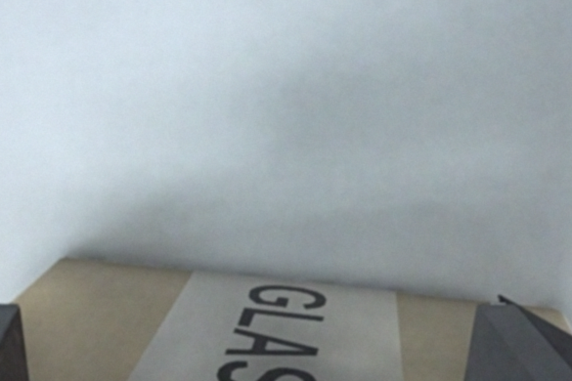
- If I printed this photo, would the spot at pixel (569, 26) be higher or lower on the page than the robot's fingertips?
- Higher.
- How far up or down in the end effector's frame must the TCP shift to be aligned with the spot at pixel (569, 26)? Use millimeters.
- 51 mm up.
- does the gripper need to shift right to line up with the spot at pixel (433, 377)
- Yes.
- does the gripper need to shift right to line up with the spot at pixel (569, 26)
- Yes.
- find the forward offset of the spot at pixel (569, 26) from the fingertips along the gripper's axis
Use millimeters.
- About 45 mm.
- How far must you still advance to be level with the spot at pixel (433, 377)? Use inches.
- About 0.4 in.
